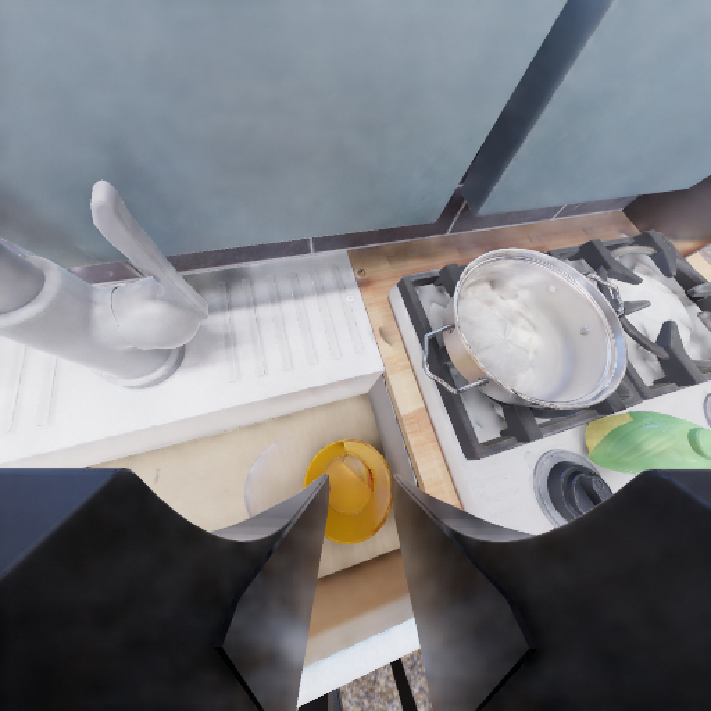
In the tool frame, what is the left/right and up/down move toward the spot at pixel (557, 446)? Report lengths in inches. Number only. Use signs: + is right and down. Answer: [5.2, 0.6]
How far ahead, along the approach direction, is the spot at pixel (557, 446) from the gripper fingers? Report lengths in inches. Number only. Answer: 1.4
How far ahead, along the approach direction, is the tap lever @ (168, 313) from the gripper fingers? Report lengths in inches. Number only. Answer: 1.4
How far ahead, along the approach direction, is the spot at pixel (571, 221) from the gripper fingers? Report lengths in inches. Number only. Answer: 8.5
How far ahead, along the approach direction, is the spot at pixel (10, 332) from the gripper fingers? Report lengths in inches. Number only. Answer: 0.3
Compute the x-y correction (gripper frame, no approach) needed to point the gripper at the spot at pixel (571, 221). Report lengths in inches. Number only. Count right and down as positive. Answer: [9.1, -5.0]
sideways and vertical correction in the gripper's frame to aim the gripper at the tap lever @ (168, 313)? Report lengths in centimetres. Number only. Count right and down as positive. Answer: [-9.5, -7.7]
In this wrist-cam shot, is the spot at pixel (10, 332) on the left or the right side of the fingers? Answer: left
